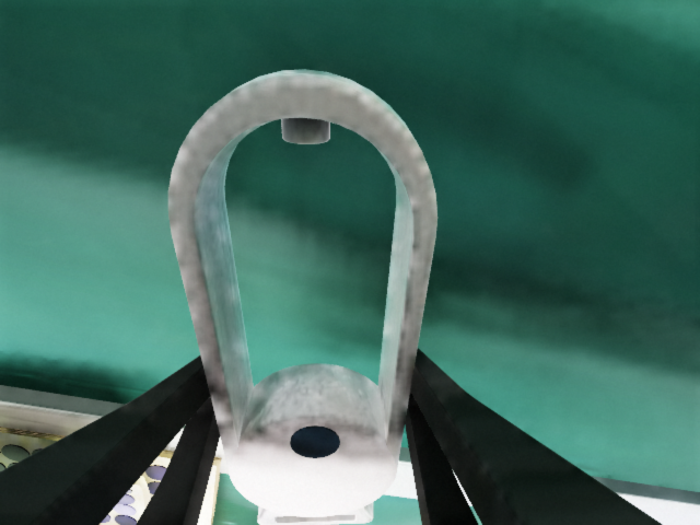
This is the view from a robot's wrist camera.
How far does the point at x=139, y=259 lie from the point of view of this shot? I need it in meters. A rough figure will do. Reply in plain English. Answer: It's about 0.16 m away.
How far does the point at x=302, y=222 lie from the point of view of this shot? I need it in meters. A rough figure will do. Reply in plain English. Answer: Depth: 0.15 m.
the camera and the point at x=363, y=466 less than 0.2 m apart? (yes/no) Answer: Yes.
Which one is more in the foreground, the point at x=211, y=407 or the point at x=435, y=78? Reply in plain English. Answer: The point at x=211, y=407, I think.
How far is the point at x=49, y=159 from me, looking through this camera? I need it in meters. A rough figure will do. Reply in plain English. Answer: Depth: 0.14 m.
What's the distance to the point at x=547, y=210 from the camera position? I need it in meters. A rough figure will do. Reply in plain English. Answer: Close to 0.15 m.
how far away is the point at x=211, y=407 from the point at x=363, y=466
I need it in meters. A rough figure will do. Reply in plain English. Answer: Straight line: 0.05 m.
I'd like to know the distance between the point at x=49, y=159 and the point at x=547, y=210. I need it in meters. A rough figure will do. Reply in plain English. Answer: I get 0.20 m.
